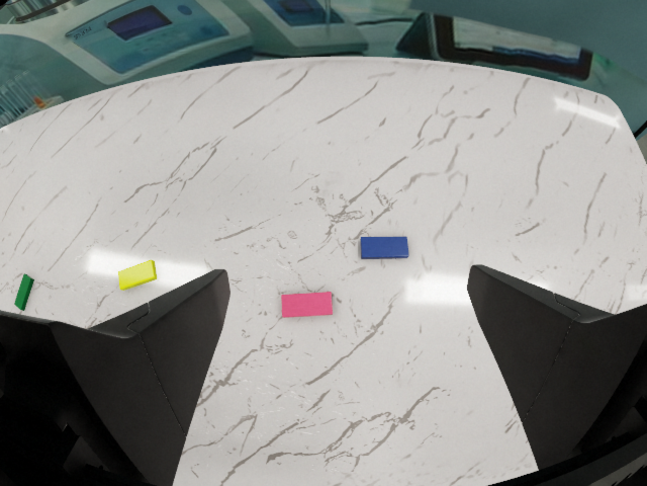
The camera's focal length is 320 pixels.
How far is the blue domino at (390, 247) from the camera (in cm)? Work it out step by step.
True span ≈ 4.4 cm
Edges: (360, 248), (408, 247)
Span in pixels = sqrt((408 - 360)^2 + (248 - 247)^2) = 48 px
Depth = focal length * true span / span in pixels = 320 * 4.4 / 48 = 29.3 cm
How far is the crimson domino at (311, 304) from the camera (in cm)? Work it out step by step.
True span ≈ 4.2 cm
Edges: (282, 306), (331, 303)
Span in pixels = sqrt((331 - 282)^2 + (306 - 303)^2) = 49 px
Depth = focal length * true span / span in pixels = 320 * 4.2 / 49 = 27.4 cm
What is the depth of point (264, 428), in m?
0.24
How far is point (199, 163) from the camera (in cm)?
33.5
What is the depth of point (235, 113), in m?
0.36
